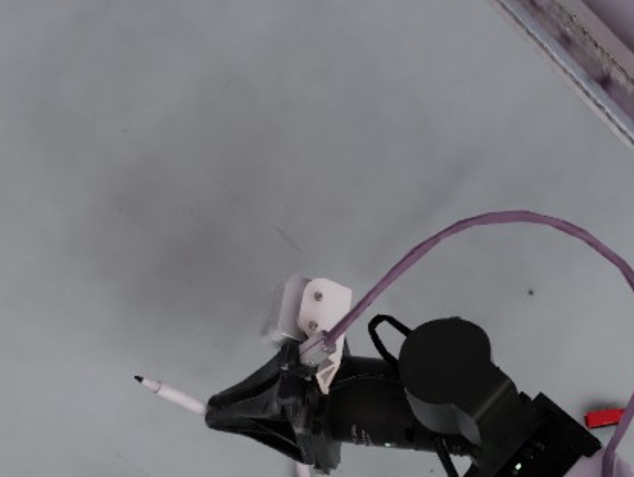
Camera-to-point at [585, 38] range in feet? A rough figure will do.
approx. 6 feet
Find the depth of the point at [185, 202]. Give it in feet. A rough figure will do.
approx. 6 feet
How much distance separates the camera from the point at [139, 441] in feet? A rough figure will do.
approx. 5 feet
